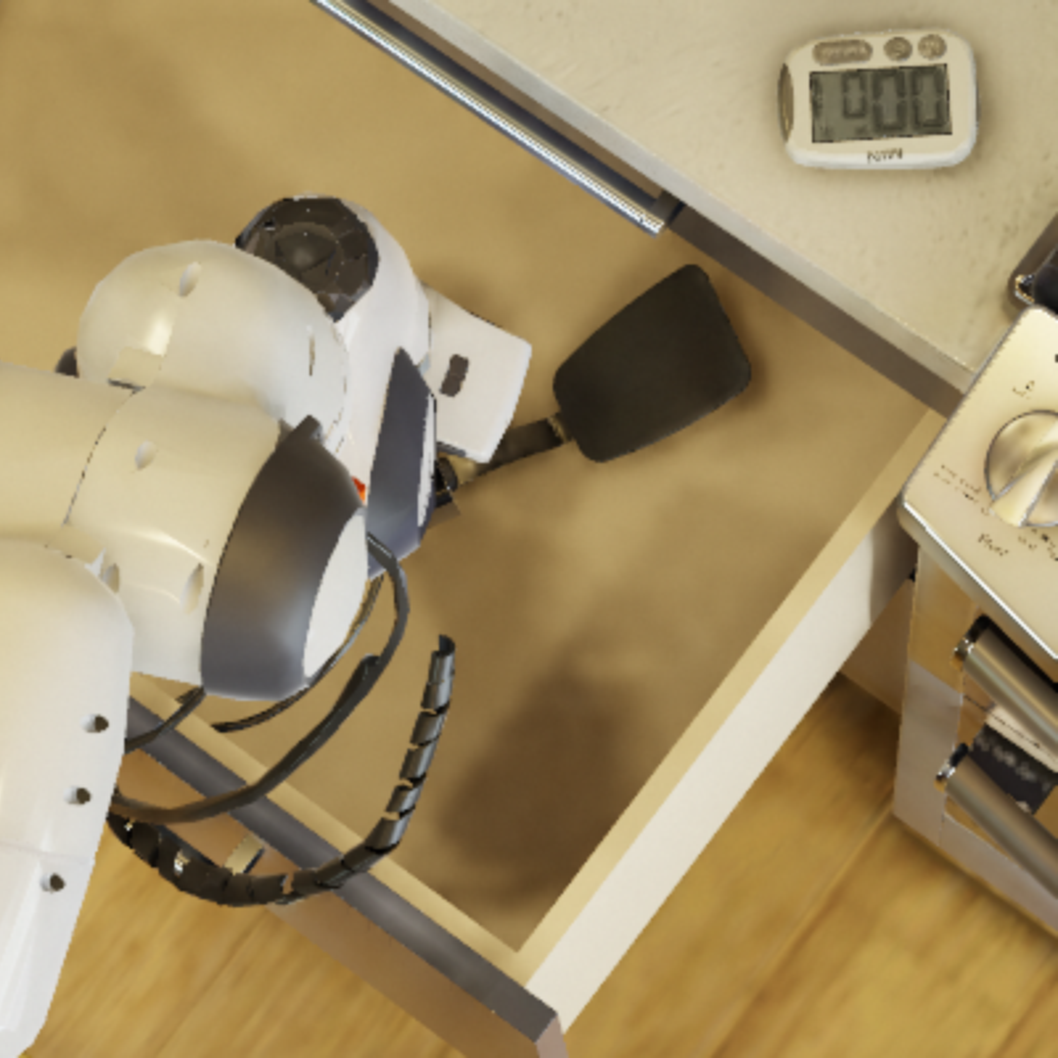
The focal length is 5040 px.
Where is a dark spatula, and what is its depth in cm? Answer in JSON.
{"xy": [601, 390], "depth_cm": 276.1}
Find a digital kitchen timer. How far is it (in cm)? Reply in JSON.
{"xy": [905, 120], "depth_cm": 229.0}
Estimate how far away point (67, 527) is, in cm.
198.0
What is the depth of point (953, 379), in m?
2.305
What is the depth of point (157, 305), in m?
2.063
